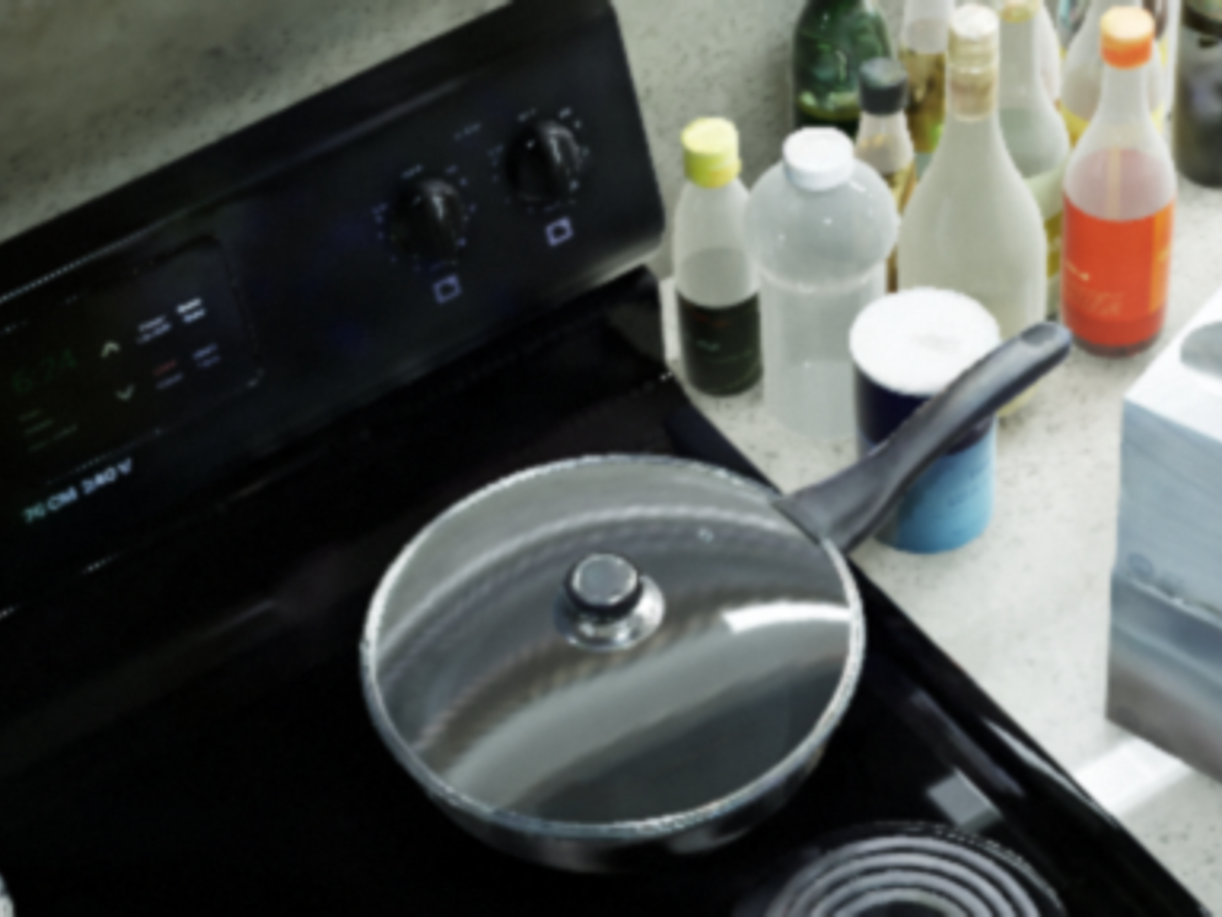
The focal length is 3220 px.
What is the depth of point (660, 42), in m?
1.975
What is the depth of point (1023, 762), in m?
1.729
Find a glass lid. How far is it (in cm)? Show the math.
Pixel: (529, 635)
Edge pixels: (360, 647), (862, 647)
Span in the image = 862 - 360 = 502 px
Real span ≈ 27.0 cm
Depth = focal length × real span / span in the image = 3220 × 27.0 / 502 = 173.2 cm
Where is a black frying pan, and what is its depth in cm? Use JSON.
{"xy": [822, 514], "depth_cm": 177.3}
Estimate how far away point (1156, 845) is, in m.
1.756
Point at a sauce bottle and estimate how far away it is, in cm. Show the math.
Pixel: (1121, 234)
Edge pixels: (1063, 209), (1173, 214)
Span in the image = √((1173 - 1063)² + (214 - 209)²) = 110 px
Real span ≈ 6.6 cm
Depth = focal length × real span / span in the image = 3220 × 6.6 / 110 = 193.2 cm
